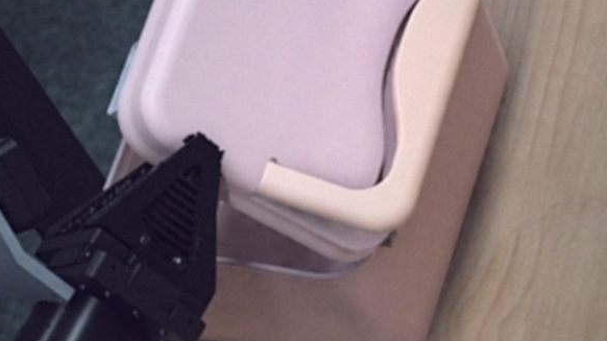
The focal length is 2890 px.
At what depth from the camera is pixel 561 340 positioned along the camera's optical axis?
5.060 feet

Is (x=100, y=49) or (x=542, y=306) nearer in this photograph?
(x=542, y=306)

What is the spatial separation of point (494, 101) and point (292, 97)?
0.228 m

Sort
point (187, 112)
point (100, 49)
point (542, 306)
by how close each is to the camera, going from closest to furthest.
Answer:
1. point (187, 112)
2. point (542, 306)
3. point (100, 49)

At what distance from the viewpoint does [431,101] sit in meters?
1.422

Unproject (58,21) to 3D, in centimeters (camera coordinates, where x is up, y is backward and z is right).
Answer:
(12.9, -250.6, -21.1)

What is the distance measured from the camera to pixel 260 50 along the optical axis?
55.49 inches

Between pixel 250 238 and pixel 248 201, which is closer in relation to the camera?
pixel 248 201

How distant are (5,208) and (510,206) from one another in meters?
0.373

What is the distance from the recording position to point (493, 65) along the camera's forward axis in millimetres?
1600

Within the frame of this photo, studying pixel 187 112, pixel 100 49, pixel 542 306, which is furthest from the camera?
pixel 100 49

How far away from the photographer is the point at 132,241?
1333 mm

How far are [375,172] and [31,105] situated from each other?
0.613m

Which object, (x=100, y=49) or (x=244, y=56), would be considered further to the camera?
(x=100, y=49)

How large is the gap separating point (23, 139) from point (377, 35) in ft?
1.945

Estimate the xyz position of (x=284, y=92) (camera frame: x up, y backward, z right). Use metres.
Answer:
(0.038, -1.411, -0.009)

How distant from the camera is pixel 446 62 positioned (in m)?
1.431

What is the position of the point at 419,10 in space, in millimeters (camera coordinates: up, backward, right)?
(79, -1439, 58)

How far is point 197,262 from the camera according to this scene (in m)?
1.351

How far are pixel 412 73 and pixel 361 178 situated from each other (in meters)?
0.058

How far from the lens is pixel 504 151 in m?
1.609

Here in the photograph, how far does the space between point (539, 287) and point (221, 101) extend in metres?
0.257

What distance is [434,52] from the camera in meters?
1.432
